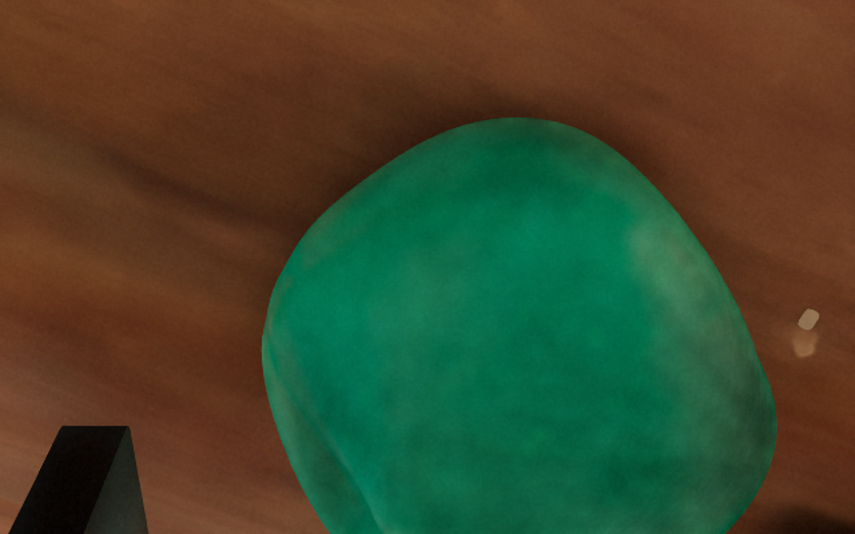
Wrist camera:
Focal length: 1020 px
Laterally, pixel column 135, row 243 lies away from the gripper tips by 0.060 m to the left.
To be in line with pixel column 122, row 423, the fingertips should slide 0.067 m to the left.
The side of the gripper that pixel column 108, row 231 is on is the left.
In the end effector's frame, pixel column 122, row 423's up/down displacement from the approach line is 0.039 m down.
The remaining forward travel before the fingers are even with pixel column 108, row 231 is 0.047 m.
